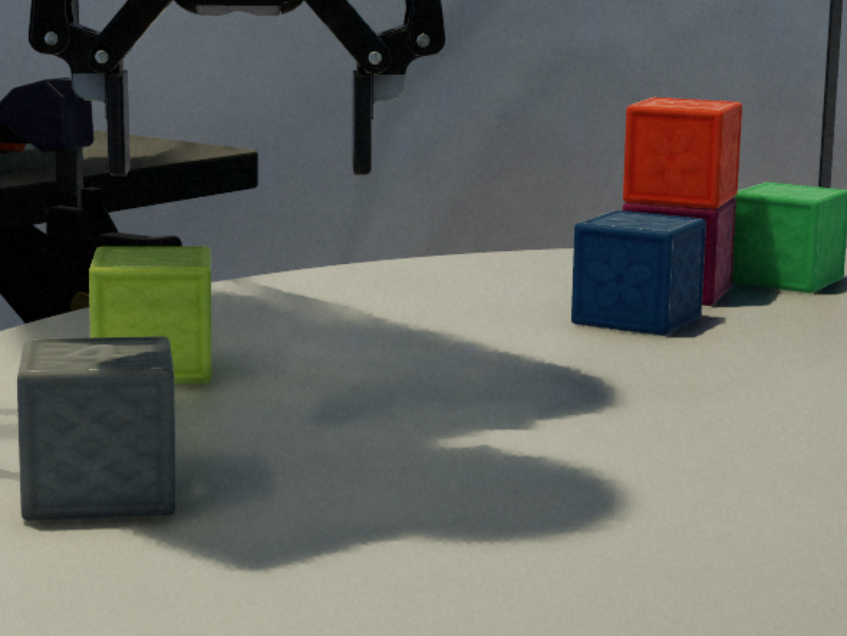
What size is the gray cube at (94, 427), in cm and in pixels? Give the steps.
True size: about 5.4 cm
Edge pixels: (18, 430), (175, 425)
Size in pixels = sqrt((175 - 18)^2 + (430 - 425)^2) = 157 px
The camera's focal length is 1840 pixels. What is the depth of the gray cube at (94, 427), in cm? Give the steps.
Distance = focal length * true size / size in pixels = 1840 * 5.4 / 157 = 63.3 cm
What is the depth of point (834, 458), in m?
0.74
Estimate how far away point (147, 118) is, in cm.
223.8
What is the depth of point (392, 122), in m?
2.02
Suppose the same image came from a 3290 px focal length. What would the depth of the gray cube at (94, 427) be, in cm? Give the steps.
Distance = focal length * true size / size in pixels = 3290 * 5.4 / 157 = 113.2 cm
